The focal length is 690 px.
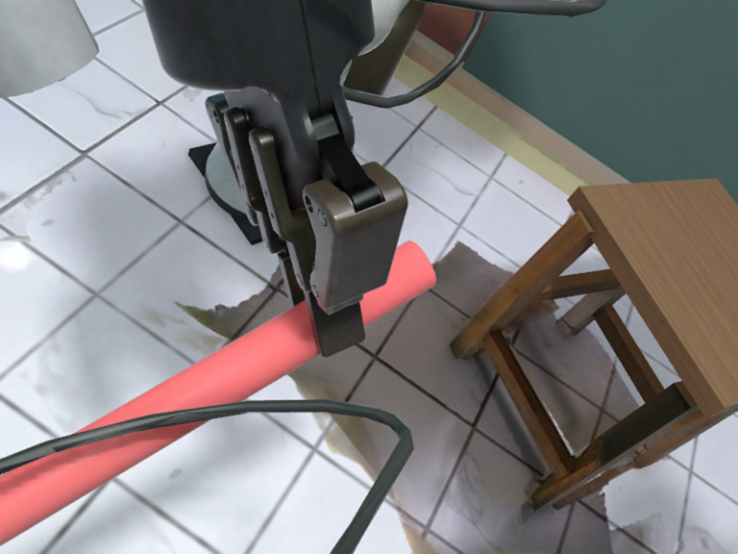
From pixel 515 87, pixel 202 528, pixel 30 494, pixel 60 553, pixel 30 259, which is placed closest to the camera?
pixel 30 494

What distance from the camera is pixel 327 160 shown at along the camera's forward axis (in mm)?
221

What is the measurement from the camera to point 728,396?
0.600 m

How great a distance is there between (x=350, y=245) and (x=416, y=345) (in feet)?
2.249

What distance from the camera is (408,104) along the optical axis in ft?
3.924

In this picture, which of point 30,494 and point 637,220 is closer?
point 30,494

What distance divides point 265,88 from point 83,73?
85.7 centimetres

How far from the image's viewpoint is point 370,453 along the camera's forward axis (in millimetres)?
782

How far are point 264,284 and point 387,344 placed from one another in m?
0.173

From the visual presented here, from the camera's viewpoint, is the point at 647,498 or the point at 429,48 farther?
the point at 429,48

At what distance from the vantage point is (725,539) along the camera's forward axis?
0.898 metres

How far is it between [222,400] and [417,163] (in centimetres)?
86.5

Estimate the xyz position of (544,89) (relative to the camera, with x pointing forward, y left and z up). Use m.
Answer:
(1.120, -0.285, 0.304)

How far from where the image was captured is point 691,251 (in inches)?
27.89

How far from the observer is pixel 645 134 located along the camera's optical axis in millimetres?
1089

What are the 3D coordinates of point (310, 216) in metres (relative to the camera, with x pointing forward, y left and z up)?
(0.225, 0.019, 0.020)

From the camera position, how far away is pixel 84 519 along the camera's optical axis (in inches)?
25.03
